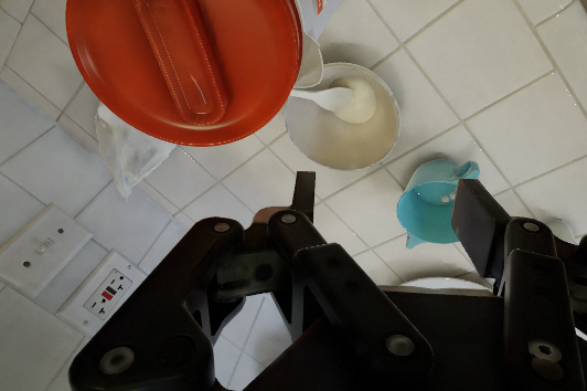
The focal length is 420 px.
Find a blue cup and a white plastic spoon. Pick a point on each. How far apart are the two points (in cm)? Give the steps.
Blue cup: pixel (423, 204), depth ~ 54.3 cm
White plastic spoon: pixel (326, 96), depth ~ 47.0 cm
Difference in the image plane ~ 17.7 cm
Depth difference = 54.3 - 47.0 = 7.3 cm
Straight-line distance = sqrt(difference in the image plane**2 + depth difference**2) = sqrt(17.7**2 + 7.3**2) = 19.1 cm
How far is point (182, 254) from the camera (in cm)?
10.2
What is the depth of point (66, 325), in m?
0.533
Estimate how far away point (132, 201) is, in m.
0.671
